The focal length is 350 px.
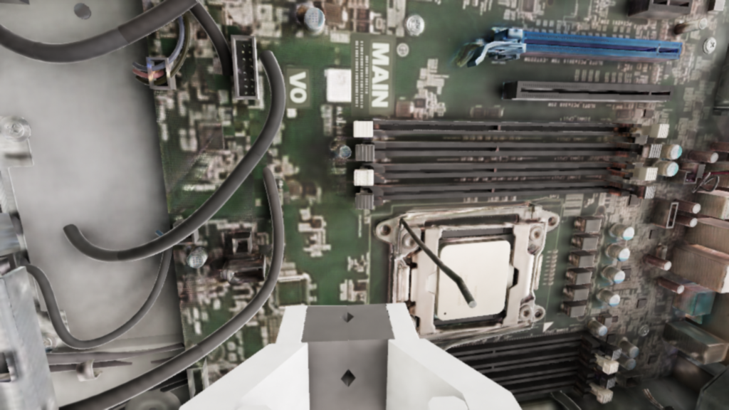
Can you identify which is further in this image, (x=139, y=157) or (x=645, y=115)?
(x=645, y=115)

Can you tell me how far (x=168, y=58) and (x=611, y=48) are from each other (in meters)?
0.20

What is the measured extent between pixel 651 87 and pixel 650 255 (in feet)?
0.33

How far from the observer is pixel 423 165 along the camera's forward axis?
165 mm

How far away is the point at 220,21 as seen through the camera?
0.457 ft

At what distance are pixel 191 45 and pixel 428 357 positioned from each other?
0.466 ft

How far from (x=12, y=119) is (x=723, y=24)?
0.34 meters

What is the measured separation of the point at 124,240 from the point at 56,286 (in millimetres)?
36

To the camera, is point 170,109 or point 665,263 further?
point 665,263

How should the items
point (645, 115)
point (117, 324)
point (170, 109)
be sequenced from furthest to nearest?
point (645, 115)
point (117, 324)
point (170, 109)

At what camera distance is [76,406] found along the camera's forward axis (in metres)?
0.10

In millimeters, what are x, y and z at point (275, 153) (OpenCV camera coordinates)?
(-39, -23, 156)

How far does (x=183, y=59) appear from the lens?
0.443ft

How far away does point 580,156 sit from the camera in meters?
0.19

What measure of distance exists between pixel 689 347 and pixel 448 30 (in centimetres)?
24.0

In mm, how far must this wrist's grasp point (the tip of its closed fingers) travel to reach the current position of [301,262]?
83

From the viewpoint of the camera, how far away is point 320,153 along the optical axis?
0.523 ft

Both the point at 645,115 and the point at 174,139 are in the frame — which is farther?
the point at 645,115

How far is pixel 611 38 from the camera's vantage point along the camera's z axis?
0.17 m

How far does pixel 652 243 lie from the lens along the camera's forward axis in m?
0.21

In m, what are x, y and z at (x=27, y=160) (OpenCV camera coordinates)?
(-0.137, -0.018, 0.144)

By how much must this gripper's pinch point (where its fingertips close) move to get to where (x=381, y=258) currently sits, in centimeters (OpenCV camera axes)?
(1.3, -0.4, 8.7)

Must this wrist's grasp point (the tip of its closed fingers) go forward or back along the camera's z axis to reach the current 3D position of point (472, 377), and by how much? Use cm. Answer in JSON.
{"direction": "back", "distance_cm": 3.2}

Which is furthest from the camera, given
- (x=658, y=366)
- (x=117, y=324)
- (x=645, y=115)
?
(x=658, y=366)

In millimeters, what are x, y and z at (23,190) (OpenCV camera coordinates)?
(-141, -6, 147)

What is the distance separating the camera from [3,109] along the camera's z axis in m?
0.14

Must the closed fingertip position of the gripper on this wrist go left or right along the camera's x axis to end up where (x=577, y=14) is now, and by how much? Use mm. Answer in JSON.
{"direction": "right", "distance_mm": 106}
